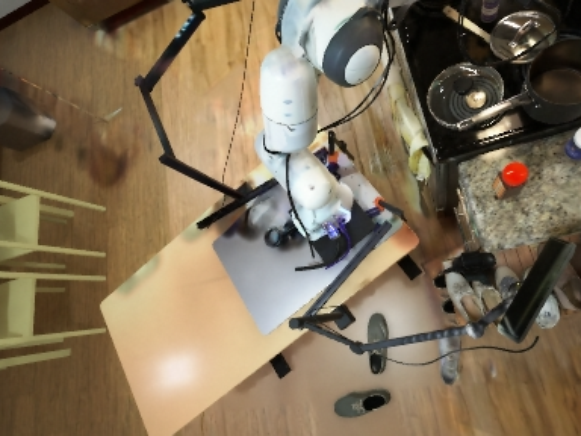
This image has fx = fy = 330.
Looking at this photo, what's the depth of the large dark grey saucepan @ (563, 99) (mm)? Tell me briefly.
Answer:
Around 821 mm.
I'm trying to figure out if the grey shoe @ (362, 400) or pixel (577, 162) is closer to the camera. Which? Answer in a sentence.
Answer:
Pixel (577, 162) is the nearer one.
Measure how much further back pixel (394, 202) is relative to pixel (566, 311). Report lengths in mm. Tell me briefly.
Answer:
783 mm more distance.
